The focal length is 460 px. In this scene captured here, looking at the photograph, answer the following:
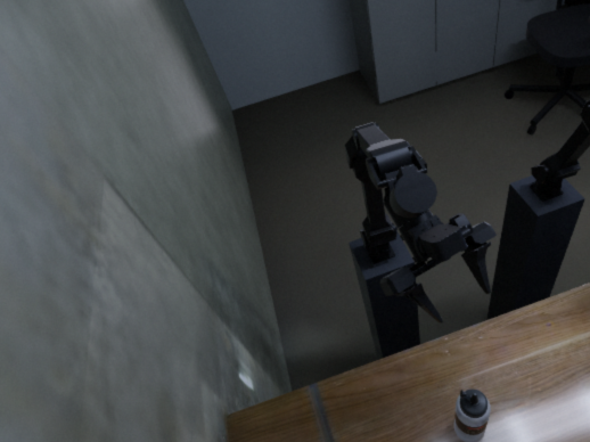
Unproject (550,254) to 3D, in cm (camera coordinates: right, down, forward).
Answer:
(79.9, 10.9, 135.3)

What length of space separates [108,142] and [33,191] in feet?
1.102

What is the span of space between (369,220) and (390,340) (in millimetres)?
564

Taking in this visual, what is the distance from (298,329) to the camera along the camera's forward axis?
2.135m

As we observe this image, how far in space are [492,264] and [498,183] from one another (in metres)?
0.538

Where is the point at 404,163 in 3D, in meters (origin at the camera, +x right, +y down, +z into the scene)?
(0.171, -0.085, 0.688)

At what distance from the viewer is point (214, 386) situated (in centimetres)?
104.8

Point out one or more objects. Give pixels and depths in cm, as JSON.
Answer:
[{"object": "white bottle", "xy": [476, 416], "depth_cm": 77.0}]

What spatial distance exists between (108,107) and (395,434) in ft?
3.052

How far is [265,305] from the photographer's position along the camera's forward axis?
6.655 feet

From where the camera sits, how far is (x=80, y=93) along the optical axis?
915 millimetres

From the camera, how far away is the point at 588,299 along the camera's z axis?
1007 mm

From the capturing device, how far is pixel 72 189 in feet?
2.466

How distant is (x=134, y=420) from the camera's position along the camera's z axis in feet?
2.227

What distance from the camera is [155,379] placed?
0.786 meters
